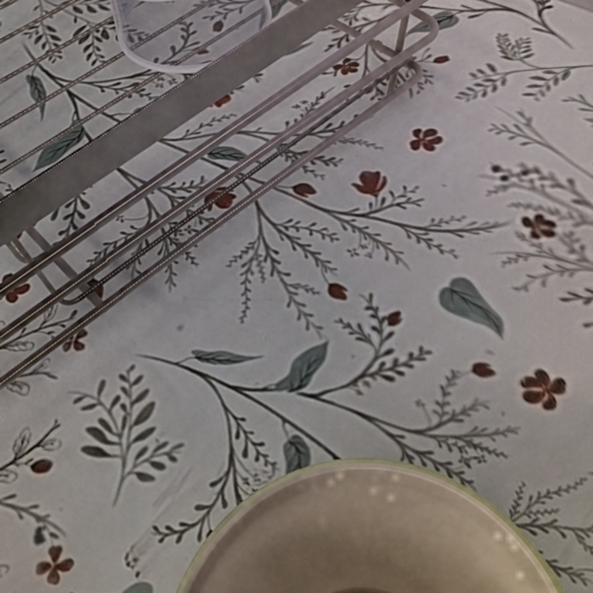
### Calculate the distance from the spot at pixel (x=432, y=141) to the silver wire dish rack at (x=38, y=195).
211mm

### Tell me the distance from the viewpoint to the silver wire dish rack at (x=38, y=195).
186mm

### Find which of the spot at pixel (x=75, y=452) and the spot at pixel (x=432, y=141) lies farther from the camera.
the spot at pixel (x=432, y=141)

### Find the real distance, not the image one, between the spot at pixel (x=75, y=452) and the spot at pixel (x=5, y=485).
28mm

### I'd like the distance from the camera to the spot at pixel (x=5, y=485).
255mm

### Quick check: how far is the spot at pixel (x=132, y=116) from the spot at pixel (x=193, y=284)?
116mm

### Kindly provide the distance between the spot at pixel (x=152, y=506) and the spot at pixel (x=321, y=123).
181mm

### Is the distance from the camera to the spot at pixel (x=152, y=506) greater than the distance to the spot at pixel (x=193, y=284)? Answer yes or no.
no

